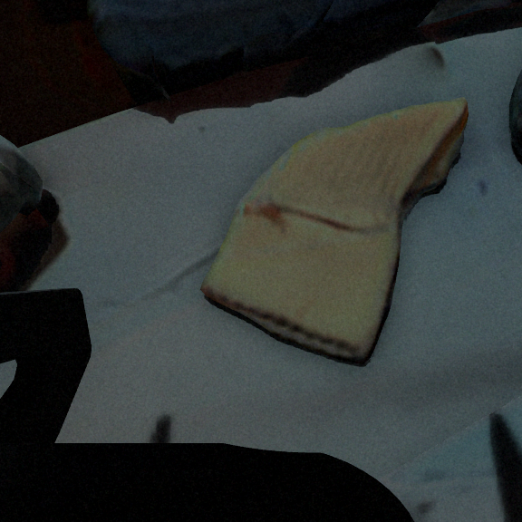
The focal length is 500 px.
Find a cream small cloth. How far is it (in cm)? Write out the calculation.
Location: (318, 217)
Edges: (264, 171), (401, 230)
Size in the image = √((401 - 264)² + (230 - 171)²) = 149 px
Real size ≈ 5.1 cm
Distance from the camera = focal length × real size / size in the image = 500 × 5.1 / 149 = 17.1 cm
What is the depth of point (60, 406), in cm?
8.8
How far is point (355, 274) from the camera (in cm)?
16.1
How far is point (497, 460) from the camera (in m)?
0.143
